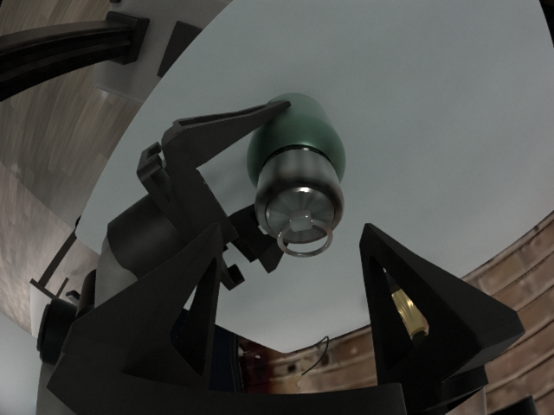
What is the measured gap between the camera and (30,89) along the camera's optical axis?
83.6 centimetres

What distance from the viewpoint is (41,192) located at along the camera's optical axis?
1254mm

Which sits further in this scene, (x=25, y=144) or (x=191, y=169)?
(x=25, y=144)

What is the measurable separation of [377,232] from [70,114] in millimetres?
1472

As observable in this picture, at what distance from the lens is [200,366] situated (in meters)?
0.081

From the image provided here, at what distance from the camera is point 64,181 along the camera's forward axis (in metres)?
1.206

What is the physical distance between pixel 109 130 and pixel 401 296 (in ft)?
4.325

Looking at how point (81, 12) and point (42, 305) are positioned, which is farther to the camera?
point (42, 305)

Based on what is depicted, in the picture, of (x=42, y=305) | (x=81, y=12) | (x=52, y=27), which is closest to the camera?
(x=52, y=27)

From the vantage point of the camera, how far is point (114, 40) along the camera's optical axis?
1.645ft

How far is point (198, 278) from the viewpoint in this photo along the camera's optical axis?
3.16 inches

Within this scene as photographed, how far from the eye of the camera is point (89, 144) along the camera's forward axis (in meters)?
1.068

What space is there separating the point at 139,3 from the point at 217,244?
90.1 centimetres

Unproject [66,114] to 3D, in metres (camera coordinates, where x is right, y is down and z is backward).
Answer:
(-1.086, -0.479, -0.955)

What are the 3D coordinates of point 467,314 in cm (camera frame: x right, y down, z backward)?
(4.4, 2.5, -4.5)

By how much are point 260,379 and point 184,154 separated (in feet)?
2.521

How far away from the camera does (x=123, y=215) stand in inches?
5.72
